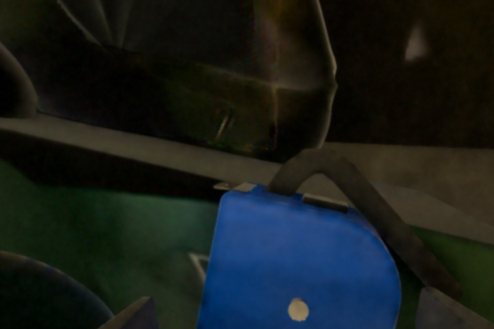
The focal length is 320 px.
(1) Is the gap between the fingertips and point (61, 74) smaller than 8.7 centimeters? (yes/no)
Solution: No
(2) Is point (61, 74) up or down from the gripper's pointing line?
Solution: Up
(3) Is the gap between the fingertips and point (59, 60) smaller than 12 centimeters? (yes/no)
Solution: No
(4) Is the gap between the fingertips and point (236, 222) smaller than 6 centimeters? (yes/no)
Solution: Yes
